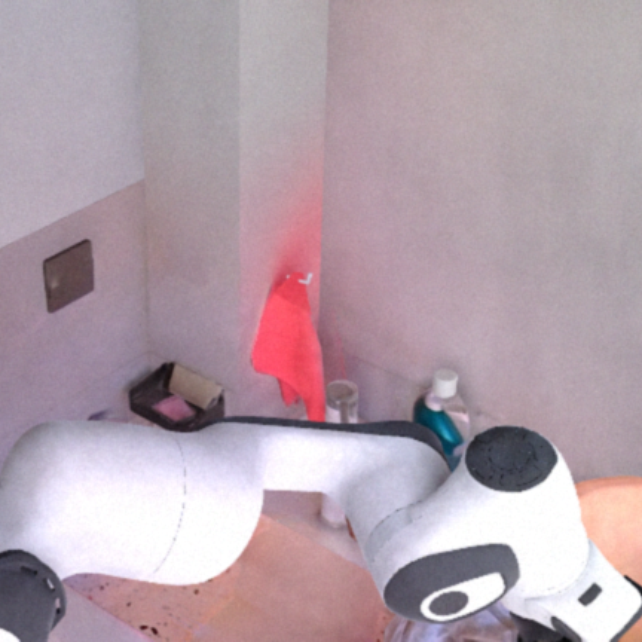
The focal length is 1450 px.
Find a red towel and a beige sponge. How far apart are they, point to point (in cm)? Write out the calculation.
Red towel: pixel (287, 339), depth ≈ 216.7 cm
Beige sponge: pixel (183, 379), depth ≈ 222.9 cm
Offset across the image ≈ 17.0 cm
Depth offset = 222.9 - 216.7 = 6.2 cm
Total distance = √(offset across the image² + depth offset²) = √(17.0² + 6.2²) = 18.1 cm
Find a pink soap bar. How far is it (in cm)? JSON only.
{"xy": [177, 409], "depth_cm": 219.8}
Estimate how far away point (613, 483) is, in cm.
154.0
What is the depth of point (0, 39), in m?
1.816
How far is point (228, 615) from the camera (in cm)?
216.7
